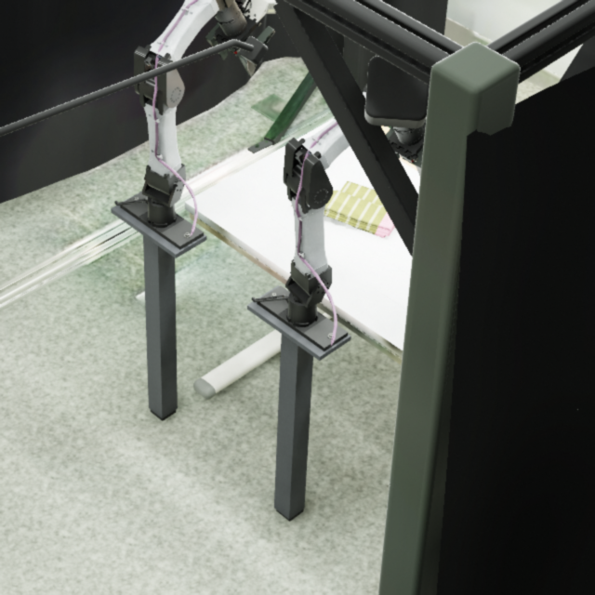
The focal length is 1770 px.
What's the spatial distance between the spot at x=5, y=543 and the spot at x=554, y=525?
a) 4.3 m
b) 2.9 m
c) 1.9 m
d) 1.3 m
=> c)
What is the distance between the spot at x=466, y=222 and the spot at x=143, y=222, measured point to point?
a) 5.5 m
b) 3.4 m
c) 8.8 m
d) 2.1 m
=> d)
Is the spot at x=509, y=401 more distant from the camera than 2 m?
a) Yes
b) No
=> a)
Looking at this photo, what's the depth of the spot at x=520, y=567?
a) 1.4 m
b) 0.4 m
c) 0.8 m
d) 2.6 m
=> d)
